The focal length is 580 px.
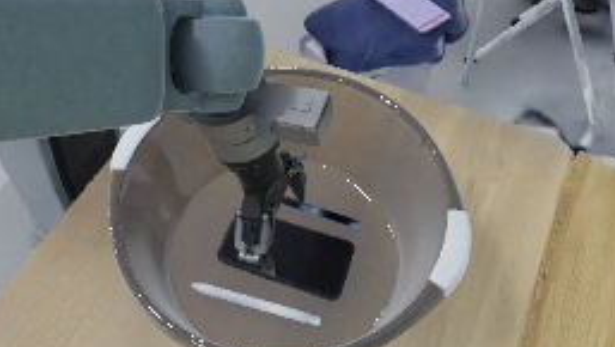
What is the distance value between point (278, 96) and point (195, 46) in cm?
9.8

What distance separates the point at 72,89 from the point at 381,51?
775 mm

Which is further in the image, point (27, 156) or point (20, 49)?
point (27, 156)

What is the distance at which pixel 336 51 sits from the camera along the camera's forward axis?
1068mm

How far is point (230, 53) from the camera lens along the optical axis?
434 millimetres

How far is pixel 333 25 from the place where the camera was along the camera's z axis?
1.100 metres

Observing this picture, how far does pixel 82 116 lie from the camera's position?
1.142 feet

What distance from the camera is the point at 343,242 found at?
745 millimetres

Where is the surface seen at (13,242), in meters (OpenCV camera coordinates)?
(-0.677, 0.160, 1.272)

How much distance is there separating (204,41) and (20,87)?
0.152m

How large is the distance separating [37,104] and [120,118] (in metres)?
0.062

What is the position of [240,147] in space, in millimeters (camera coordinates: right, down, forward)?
(-61, -24, 512)

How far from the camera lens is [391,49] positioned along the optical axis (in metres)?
1.048

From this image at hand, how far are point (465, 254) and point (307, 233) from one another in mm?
227

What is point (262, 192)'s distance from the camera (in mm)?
586

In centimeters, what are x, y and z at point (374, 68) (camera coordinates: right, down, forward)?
(11.5, -18.8, 103.5)

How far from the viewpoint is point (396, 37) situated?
41.93 inches

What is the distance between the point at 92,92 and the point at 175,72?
9.7cm

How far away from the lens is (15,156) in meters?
0.934
